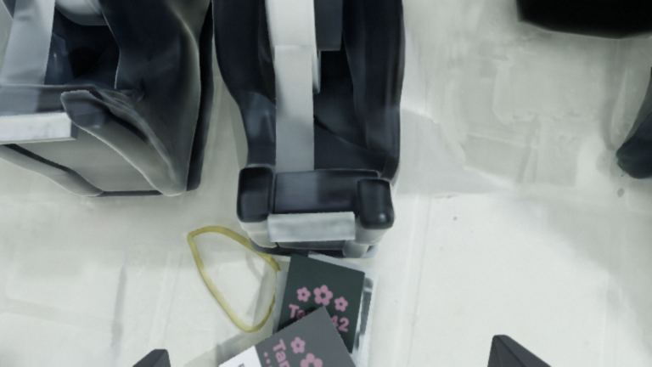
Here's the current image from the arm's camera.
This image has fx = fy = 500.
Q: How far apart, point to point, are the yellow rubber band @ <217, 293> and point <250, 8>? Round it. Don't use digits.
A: Fifteen centimetres.
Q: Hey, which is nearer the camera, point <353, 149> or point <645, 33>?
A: Point <353, 149>.
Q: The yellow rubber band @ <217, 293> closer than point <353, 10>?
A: No.
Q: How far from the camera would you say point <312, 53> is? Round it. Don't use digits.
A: Eighteen centimetres.
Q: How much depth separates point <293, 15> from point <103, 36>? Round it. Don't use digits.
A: Nine centimetres.
